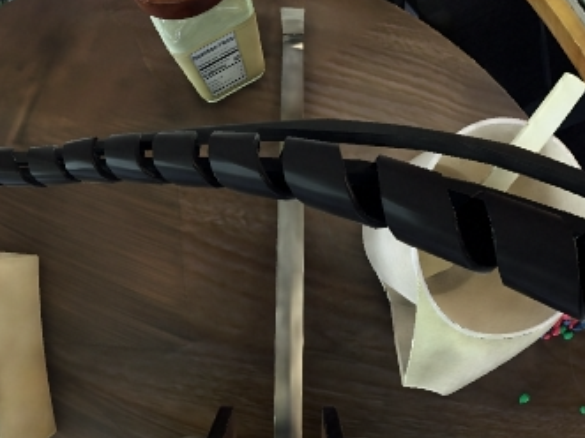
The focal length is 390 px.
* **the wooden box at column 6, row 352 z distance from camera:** 7 in
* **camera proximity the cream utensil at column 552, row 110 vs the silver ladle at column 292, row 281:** the cream utensil
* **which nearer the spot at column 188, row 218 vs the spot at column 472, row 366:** the spot at column 472, row 366
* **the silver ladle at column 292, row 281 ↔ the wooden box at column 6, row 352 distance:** 7 in
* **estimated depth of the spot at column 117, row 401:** 9 in
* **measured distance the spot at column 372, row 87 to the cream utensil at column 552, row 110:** 5 in
